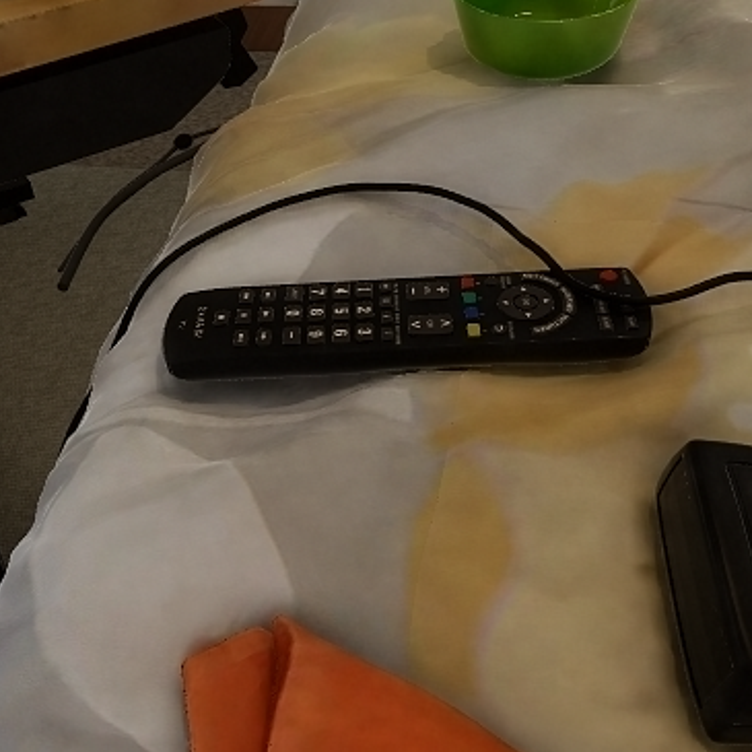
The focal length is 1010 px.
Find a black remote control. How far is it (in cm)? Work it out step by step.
Position in the image: (551, 330)
Opposite edges: (163, 336), (651, 313)
Size in the image = sqrt((651 - 163)^2 + (336 - 313)^2) = 489 px
True size ≈ 21.2 cm
Distance from the camera = focal length * true size / size in the image = 1010 * 21.2 / 489 = 43.8 cm
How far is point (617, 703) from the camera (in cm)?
31.9
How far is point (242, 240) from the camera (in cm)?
51.8
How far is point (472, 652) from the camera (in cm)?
33.6
